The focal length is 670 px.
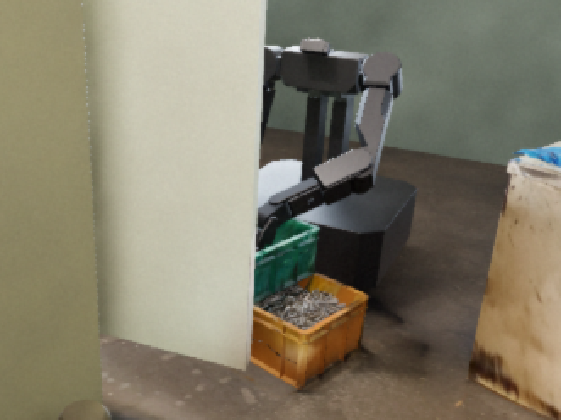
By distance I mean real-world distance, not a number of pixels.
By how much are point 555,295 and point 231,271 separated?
825 millimetres

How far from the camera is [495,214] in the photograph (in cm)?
311.1

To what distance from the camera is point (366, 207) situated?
2.37m

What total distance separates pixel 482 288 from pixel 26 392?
1.72m

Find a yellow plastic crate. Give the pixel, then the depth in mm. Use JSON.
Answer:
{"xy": [304, 349], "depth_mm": 1731}

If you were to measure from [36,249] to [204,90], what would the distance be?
0.42 m

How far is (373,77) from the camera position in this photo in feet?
6.87

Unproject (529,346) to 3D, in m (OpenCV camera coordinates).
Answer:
(0.631, 0.349, 1.724)

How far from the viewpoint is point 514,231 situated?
168.4 centimetres

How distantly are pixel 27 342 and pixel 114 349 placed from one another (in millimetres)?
792

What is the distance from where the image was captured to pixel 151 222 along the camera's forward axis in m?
1.36

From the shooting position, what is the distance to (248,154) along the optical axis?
1.24 meters

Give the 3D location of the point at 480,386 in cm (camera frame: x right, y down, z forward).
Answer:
(54.6, 48.8, 184.6)

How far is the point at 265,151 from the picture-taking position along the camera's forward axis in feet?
12.50

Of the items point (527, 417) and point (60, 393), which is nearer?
point (60, 393)

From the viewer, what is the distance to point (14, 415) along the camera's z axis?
1.12m

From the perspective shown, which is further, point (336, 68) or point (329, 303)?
point (336, 68)
